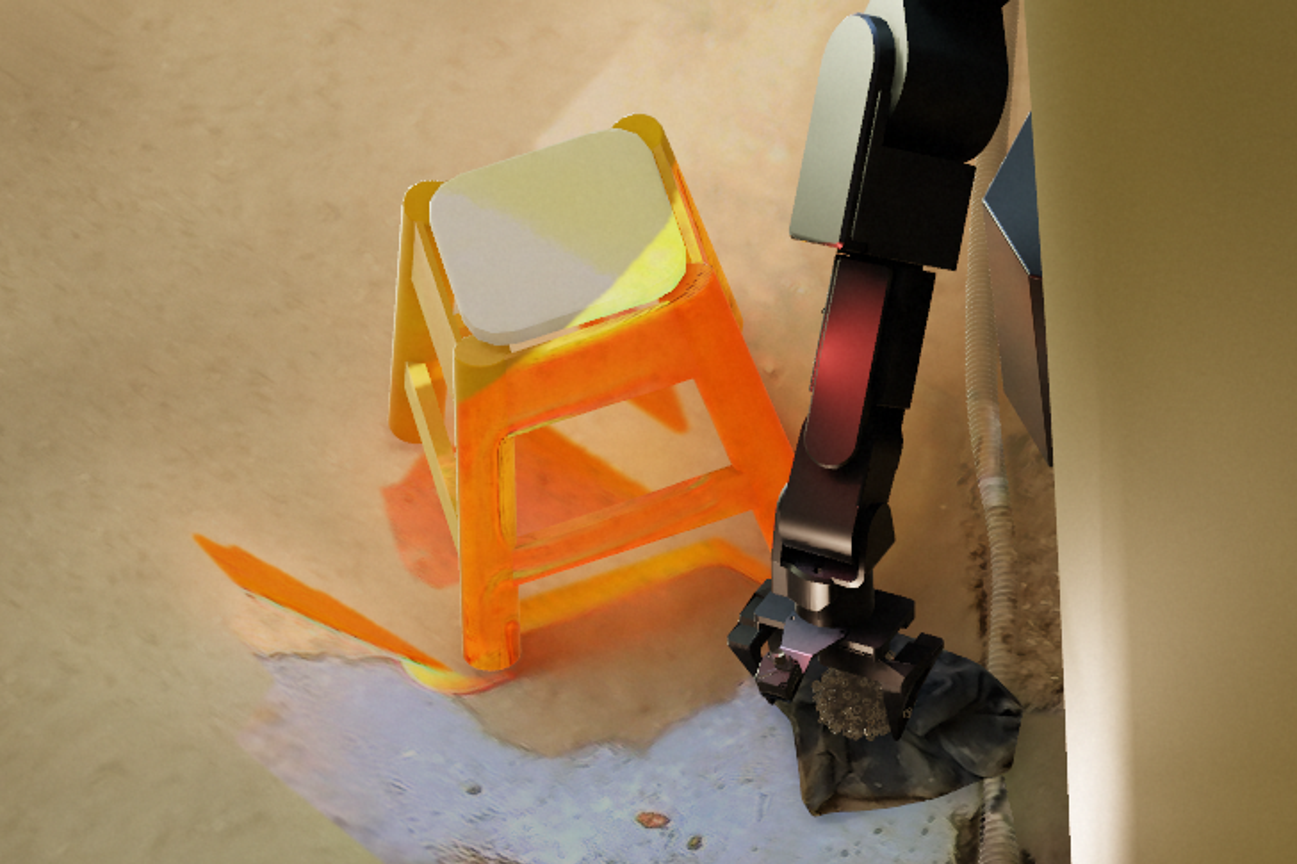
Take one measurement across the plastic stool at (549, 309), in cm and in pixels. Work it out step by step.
Physical size ~ 30.2 cm
Endpoints: (501, 160), (627, 550)
Size in pixels = sqrt((627 - 501)**2 + (550 - 160)**2) = 410 px
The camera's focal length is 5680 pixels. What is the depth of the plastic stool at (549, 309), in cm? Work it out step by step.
Distance from the camera = focal length * physical size / size in pixels = 5680 * 30.2 / 410 = 418.4 cm
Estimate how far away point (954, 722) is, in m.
4.14
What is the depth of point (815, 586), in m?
4.06
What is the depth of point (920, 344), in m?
4.07
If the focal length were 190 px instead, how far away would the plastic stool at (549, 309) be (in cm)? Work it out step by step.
Distance from the camera = focal length * physical size / size in pixels = 190 * 30.2 / 410 = 14.0 cm
